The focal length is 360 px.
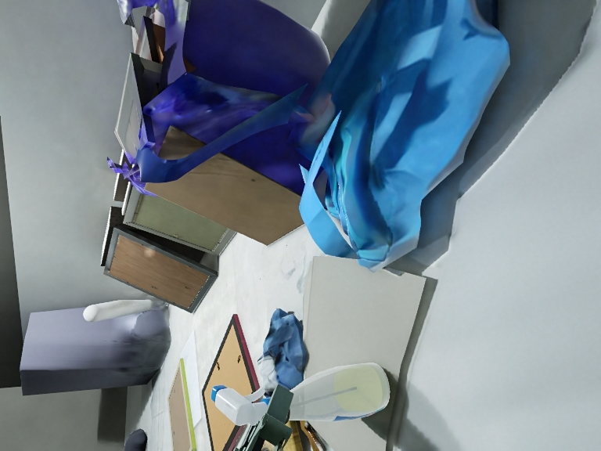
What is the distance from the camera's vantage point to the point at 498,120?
0.412m

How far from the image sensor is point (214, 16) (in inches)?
21.54

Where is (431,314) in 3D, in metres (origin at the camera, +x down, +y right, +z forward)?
(0.114, 0.168, 0.457)

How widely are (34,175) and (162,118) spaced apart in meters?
0.693

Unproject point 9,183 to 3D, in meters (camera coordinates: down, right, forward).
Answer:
(-0.118, -0.821, 1.009)

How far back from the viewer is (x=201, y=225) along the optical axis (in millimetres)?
1076

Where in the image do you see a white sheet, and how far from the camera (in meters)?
(187, 351), 1.382 meters

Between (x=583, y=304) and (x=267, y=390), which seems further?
(x=267, y=390)

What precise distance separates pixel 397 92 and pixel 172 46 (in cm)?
32.3

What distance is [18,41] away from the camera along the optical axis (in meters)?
0.729

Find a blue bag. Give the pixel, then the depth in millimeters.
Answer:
[387, 141], 475 millimeters

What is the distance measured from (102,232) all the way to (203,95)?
936mm

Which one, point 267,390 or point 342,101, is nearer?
point 342,101

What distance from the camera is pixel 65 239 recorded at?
125.2 centimetres

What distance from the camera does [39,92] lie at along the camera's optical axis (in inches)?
32.32

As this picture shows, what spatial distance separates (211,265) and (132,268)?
27.1 cm

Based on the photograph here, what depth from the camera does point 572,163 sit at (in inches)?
13.48

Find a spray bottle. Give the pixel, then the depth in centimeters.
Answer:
(344,400), 44.7 centimeters

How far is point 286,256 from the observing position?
80.3 centimetres

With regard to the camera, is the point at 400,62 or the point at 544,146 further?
the point at 400,62
